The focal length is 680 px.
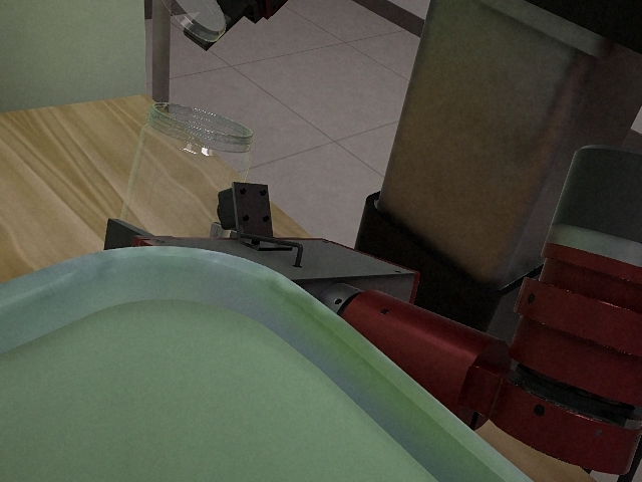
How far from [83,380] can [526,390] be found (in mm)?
164

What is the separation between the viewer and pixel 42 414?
19.6 cm

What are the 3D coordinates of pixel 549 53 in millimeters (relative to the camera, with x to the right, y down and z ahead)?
(156, -128, 466)

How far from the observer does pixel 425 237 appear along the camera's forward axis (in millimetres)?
613

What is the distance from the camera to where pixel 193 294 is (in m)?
0.200

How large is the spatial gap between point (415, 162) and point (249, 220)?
236 millimetres

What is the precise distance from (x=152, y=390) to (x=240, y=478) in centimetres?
4.8

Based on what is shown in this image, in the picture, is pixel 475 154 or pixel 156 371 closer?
pixel 156 371

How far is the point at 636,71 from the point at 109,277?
0.460 m

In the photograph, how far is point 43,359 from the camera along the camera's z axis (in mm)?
187

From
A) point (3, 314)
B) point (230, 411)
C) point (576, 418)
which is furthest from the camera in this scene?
point (576, 418)

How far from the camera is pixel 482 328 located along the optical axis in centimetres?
59.8

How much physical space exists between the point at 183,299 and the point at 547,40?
0.362 m

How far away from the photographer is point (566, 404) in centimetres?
25.9

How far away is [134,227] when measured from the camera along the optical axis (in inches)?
16.43

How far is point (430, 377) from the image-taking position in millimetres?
295

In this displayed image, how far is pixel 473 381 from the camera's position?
287 mm

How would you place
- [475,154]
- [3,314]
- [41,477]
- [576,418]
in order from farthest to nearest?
[475,154] > [576,418] > [41,477] > [3,314]

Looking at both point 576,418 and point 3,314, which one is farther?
point 576,418

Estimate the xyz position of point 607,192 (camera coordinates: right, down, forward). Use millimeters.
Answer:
(107, -18, 253)

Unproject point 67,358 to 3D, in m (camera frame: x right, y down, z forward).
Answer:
(-0.072, 0.034, 0.193)

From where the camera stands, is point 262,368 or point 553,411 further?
point 553,411

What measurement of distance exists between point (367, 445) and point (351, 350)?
0.029 metres
